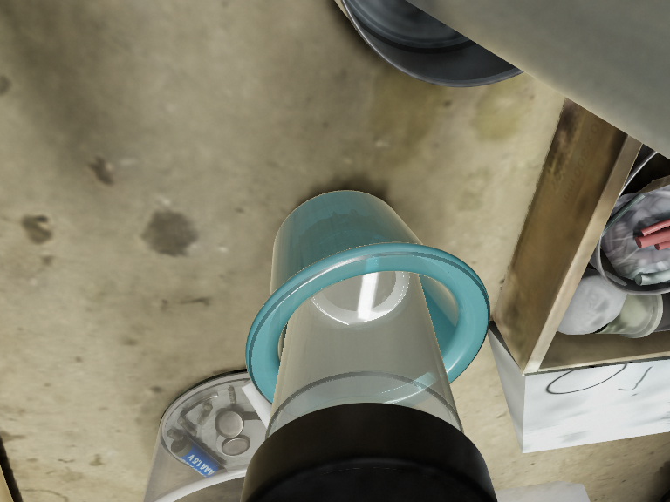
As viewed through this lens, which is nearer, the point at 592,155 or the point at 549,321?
the point at 592,155

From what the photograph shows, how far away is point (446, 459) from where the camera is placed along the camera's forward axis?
8.0cm

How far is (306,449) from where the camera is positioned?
8.2 centimetres

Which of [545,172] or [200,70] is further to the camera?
[545,172]

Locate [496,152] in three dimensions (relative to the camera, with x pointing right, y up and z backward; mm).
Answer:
(66, 41, -194)

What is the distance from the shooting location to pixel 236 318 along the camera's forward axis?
0.221m

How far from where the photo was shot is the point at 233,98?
161 mm

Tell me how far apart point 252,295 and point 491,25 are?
0.525 ft

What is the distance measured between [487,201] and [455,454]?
145mm

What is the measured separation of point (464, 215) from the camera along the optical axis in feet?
0.691

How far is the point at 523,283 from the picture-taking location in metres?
0.220

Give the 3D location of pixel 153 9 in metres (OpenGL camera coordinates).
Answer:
(-0.053, 0.071, -0.141)

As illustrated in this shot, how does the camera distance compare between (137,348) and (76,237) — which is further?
(137,348)

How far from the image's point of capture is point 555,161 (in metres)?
0.193

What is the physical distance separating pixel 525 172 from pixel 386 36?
0.088 meters

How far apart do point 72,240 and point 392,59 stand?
0.135 metres

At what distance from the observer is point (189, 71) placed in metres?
0.153
